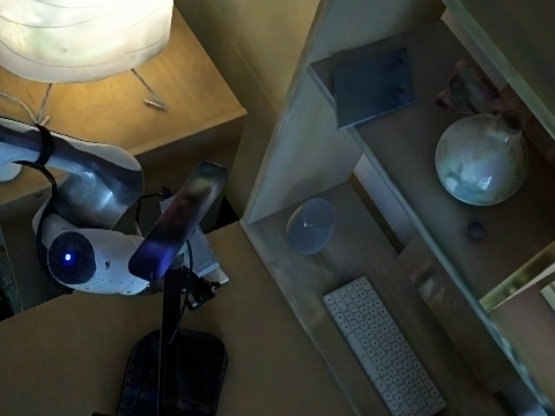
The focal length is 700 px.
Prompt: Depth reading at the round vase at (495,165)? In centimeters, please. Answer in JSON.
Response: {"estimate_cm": 80.5}

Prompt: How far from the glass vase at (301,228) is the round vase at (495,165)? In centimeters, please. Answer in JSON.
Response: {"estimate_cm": 49.6}

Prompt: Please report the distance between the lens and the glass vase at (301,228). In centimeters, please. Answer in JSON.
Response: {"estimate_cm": 124.6}

